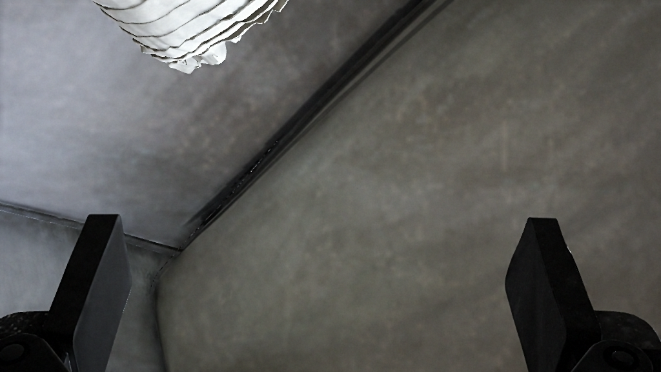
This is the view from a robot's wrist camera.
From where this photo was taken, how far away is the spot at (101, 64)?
20.8 in.
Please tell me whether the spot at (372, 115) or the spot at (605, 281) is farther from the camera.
The spot at (372, 115).
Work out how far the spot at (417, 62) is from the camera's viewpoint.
20.8 in.
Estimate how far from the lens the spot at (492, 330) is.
18.2 in.
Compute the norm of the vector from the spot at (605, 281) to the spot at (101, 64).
14.0 in.
